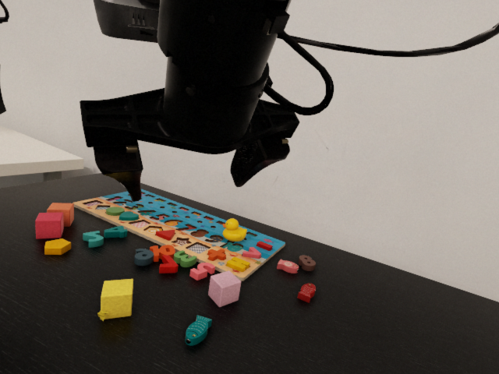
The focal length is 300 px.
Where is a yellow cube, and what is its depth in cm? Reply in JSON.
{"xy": [114, 299], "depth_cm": 37.0}
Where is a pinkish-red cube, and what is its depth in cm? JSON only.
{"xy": [54, 230], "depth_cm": 51.8}
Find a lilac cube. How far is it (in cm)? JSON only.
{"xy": [228, 290], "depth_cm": 43.2}
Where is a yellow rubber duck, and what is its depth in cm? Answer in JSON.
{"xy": [232, 227], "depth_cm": 61.2}
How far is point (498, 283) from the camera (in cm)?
61.2
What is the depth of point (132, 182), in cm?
21.1
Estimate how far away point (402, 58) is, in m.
0.60
